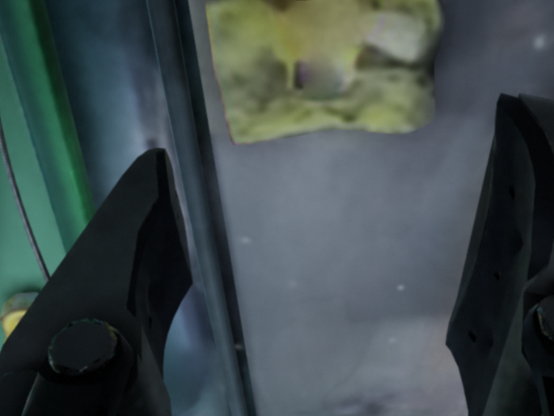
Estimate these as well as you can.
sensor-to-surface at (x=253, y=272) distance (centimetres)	19
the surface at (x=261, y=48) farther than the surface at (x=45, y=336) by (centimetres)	3
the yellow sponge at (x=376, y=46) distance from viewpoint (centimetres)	13
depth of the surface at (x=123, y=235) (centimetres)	11
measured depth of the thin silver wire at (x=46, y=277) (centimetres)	12
